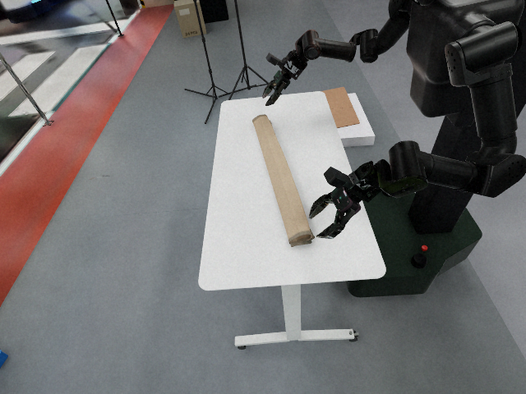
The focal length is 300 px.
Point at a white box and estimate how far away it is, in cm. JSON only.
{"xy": [362, 131], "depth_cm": 256.3}
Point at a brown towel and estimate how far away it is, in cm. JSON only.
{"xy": [292, 205], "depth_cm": 113.8}
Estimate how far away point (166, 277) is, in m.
1.93
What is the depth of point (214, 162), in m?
1.40
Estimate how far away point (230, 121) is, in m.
1.64
